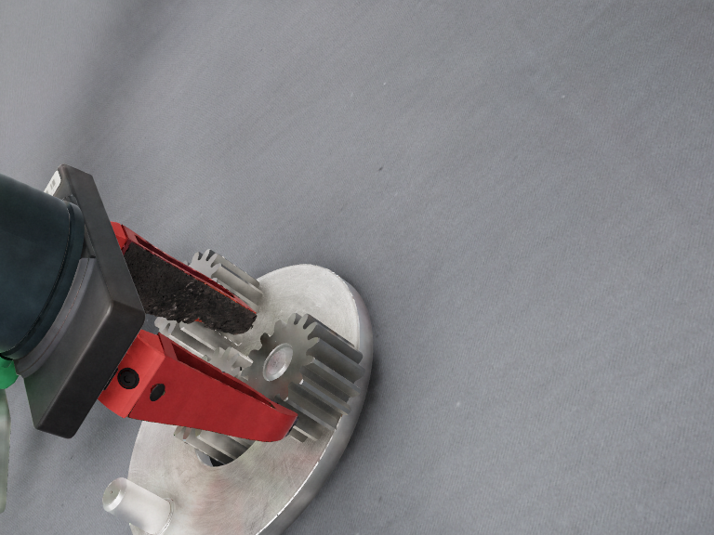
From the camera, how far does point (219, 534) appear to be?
0.52 meters

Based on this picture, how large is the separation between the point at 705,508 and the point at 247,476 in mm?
204

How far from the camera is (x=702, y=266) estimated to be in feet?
1.40

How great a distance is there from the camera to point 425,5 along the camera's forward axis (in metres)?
0.64

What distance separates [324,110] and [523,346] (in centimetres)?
22.7

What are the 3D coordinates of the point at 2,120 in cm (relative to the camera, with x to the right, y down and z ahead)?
(-25.9, -10.8, 99.8)

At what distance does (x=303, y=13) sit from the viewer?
2.393 ft

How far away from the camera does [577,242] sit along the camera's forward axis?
47.5 cm

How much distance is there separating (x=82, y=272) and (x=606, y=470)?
0.18 metres

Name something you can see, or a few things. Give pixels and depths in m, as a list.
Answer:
- silver gear (323, 397): 0.496 m

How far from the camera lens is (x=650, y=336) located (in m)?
0.43

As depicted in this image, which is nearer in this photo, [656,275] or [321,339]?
[656,275]

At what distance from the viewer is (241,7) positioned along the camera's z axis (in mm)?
793

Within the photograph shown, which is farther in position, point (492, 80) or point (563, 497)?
point (492, 80)

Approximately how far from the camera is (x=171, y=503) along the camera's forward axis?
1.821 ft

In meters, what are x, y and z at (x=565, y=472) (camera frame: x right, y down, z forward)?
(0.065, 0.063, 0.423)

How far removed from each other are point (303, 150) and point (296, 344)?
168 millimetres

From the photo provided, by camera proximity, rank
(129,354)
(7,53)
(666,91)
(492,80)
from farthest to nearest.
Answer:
(7,53), (492,80), (666,91), (129,354)
